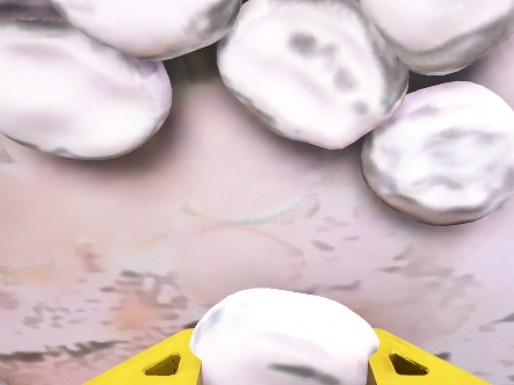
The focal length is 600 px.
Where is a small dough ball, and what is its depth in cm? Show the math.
Pixel: (422, 171)
Edge pixels: (393, 211), (503, 100)
Apparent size = sqrt((503 - 393)^2 + (211 - 100)^2) = 156 px
Physical size: about 3.0 cm
Depth = focal length * physical size / apparent size = 600 * 3.0 / 156 = 11.5 cm
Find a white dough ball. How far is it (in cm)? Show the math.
Pixel: (290, 372)
Edge pixels: (192, 353), (374, 353)
Apparent size = 374 - 192 = 182 px
Physical size: about 3.0 cm
Depth = focal length * physical size / apparent size = 600 * 3.0 / 182 = 9.9 cm
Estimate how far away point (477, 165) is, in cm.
11.1
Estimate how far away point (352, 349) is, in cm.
9.5
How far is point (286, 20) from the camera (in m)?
0.09
